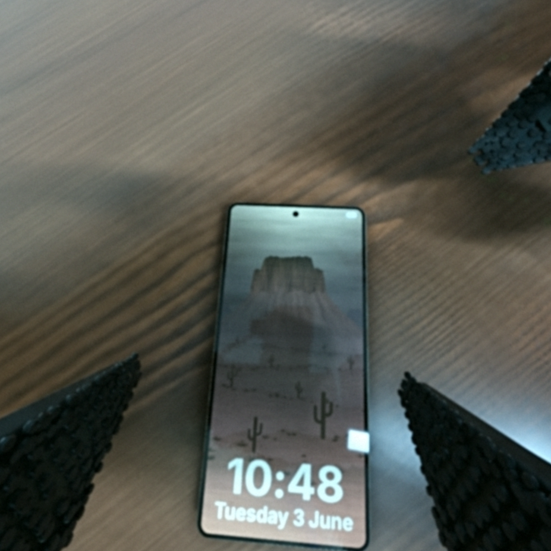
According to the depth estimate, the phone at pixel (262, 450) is 5 in from the camera.
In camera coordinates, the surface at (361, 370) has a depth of 5 in.
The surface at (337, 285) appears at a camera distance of 5 in.
